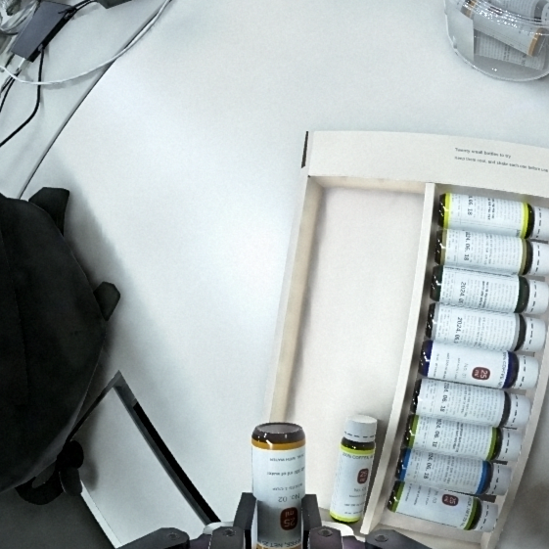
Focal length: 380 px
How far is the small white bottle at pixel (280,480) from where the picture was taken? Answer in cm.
14.2cm
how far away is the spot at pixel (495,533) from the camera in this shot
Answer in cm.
17.6cm
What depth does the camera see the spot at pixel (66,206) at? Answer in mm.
418mm
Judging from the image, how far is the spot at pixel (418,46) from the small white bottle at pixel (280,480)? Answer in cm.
33.2cm
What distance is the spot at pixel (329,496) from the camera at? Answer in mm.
250mm
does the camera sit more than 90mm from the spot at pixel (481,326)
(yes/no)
Yes
